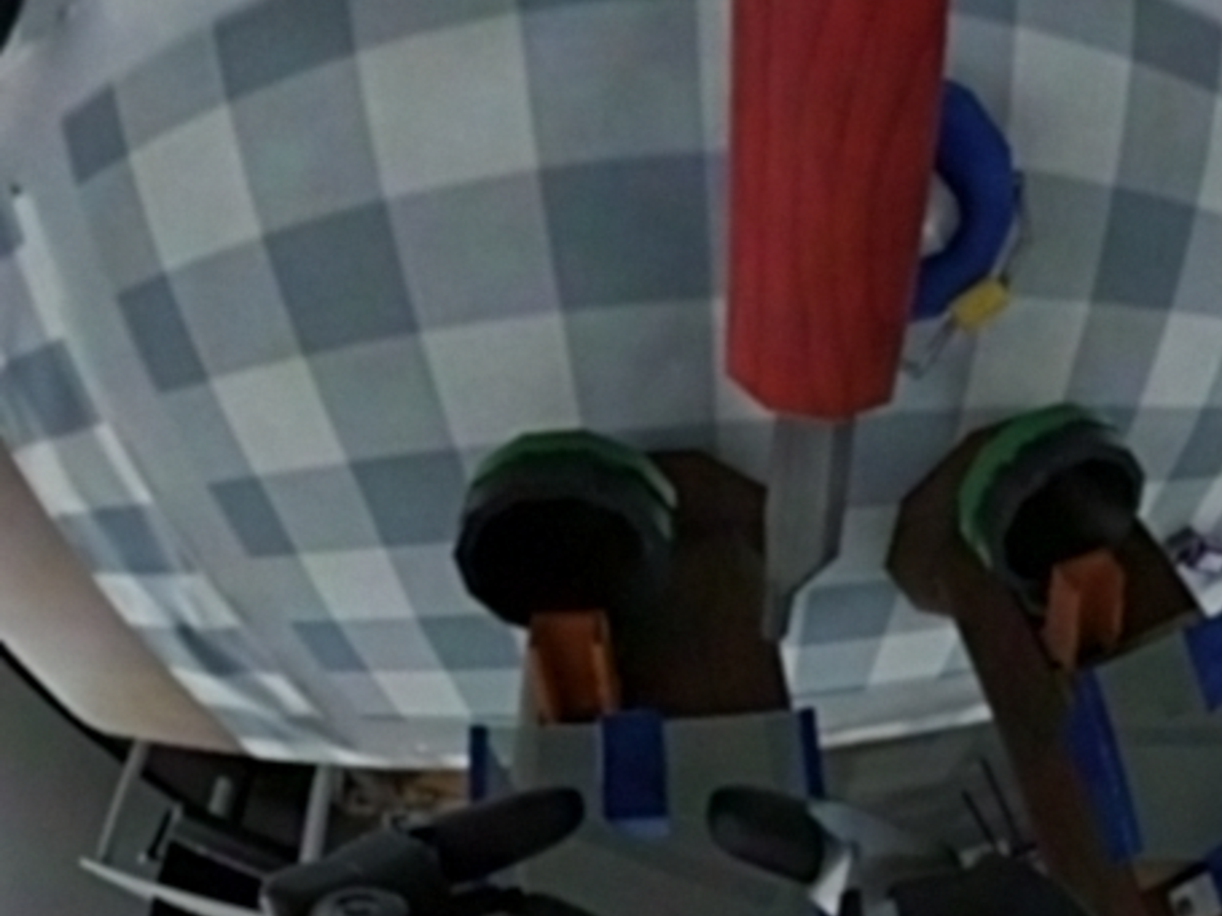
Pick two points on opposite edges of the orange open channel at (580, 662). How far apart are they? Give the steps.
Physical size ≈ 2.4 cm
Opposite edges: (531, 672), (612, 656)
Apparent size = √((612 - 531)² + (672 - 656)²) = 83 px
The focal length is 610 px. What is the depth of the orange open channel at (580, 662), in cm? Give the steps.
Depth = focal length × physical size / apparent size = 610 × 2.4 / 83 = 17.6 cm
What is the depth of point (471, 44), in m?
0.142
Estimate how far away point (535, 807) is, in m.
0.106
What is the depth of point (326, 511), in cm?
26.1
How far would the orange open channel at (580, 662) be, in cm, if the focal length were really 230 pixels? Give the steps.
Depth = focal length × physical size / apparent size = 230 × 2.4 / 83 = 6.7 cm
